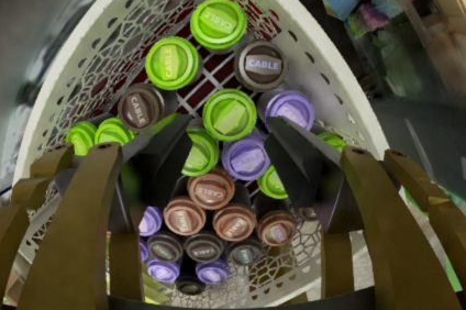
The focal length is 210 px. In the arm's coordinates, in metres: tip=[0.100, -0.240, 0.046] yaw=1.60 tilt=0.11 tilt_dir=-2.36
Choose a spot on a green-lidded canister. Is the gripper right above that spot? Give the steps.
Green-lidded canister: pixel (241, 117)
Where the gripper would land: (232, 118)
Gap right in the image: about 0.007 m
Gap up in the image: about 0.002 m
Image right, in the arm's axes = (cos(yaw), sin(yaw)) = (cos(1.60), sin(1.60)) = (-0.029, 1.000)
Image up, in the arm's axes = (-sin(yaw), cos(yaw)) = (-1.000, -0.029)
Move = gap right * image right + gap up * image up = 0.007 * (-0.029, 1.000) + 0.002 * (-1.000, -0.029) = (-0.002, 0.007) m
New position = tip + move = (0.100, -0.240) + (-0.002, 0.007) = (0.098, -0.233) m
Length of the move = sqrt((-0.002)^2 + 0.007^2) = 0.007 m
Lined up (within 0.02 m)? 0.007 < 0.02, so yes
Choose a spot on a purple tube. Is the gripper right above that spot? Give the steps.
Purple tube: pixel (250, 156)
Where the gripper would land: (232, 118)
Gap right in the image: about 0.017 m
Gap up in the image: about -0.036 m
Image right, in the arm's axes = (cos(yaw), sin(yaw)) = (cos(1.60), sin(1.60)) = (-0.029, 1.000)
Image up, in the arm's axes = (-sin(yaw), cos(yaw)) = (-1.000, -0.029)
Move = gap right * image right + gap up * image up = 0.017 * (-0.029, 1.000) + (-0.036) * (-1.000, -0.029) = (0.036, 0.018) m
New position = tip + move = (0.100, -0.240) + (0.036, 0.018) = (0.136, -0.222) m
Length of the move = sqrt(0.036^2 + 0.018^2) = 0.040 m
Lined up (within 0.02 m)? 0.040 >= 0.02, so no
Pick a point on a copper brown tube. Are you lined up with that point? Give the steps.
Copper brown tube: pixel (209, 197)
Where the gripper would land: (232, 118)
Gap right in the image: about -0.022 m
Gap up in the image: about -0.082 m
Image right, in the arm's axes = (cos(yaw), sin(yaw)) = (cos(1.60), sin(1.60)) = (-0.029, 1.000)
Image up, in the arm's axes = (-sin(yaw), cos(yaw)) = (-1.000, -0.029)
Move = gap right * image right + gap up * image up = -0.022 * (-0.029, 1.000) + (-0.082) * (-1.000, -0.029) = (0.083, -0.020) m
New position = tip + move = (0.100, -0.240) + (0.083, -0.020) = (0.183, -0.260) m
Length of the move = sqrt(0.083^2 + (-0.020)^2) = 0.085 m
Lined up (within 0.02 m)? 0.085 >= 0.02, so no
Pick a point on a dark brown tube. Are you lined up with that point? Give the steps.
Dark brown tube: pixel (254, 67)
Where the gripper would land: (232, 118)
Gap right in the image: about 0.017 m
Gap up in the image: about 0.048 m
Image right, in the arm's axes = (cos(yaw), sin(yaw)) = (cos(1.60), sin(1.60)) = (-0.029, 1.000)
Image up, in the arm's axes = (-sin(yaw), cos(yaw)) = (-1.000, -0.029)
Move = gap right * image right + gap up * image up = 0.017 * (-0.029, 1.000) + 0.048 * (-1.000, -0.029) = (-0.048, 0.016) m
New position = tip + move = (0.100, -0.240) + (-0.048, 0.016) = (0.052, -0.224) m
Length of the move = sqrt((-0.048)^2 + 0.016^2) = 0.051 m
Lined up (within 0.02 m)? 0.051 >= 0.02, so no
